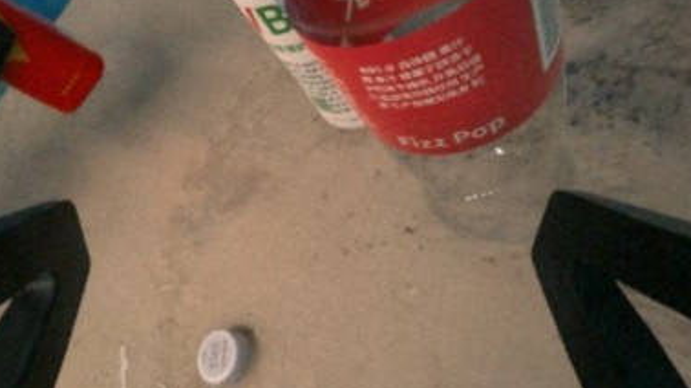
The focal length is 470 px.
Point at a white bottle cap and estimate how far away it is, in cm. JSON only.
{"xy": [223, 348], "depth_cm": 27.0}
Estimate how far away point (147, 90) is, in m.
0.48
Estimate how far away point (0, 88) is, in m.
0.76
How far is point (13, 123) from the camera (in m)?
0.63
